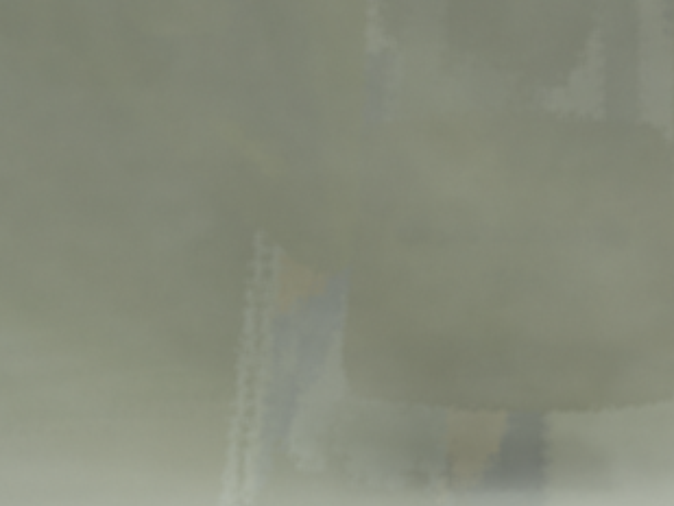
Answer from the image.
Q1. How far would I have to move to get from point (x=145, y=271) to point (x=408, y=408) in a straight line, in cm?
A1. Straight line: 2.6 centimetres.

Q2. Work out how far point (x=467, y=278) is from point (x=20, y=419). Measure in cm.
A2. Best guess: 4.2 centimetres.

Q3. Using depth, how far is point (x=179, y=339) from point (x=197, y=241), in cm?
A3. 1.3 centimetres

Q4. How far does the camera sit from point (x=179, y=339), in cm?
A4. Roughly 8.4 centimetres from the viewpoint.

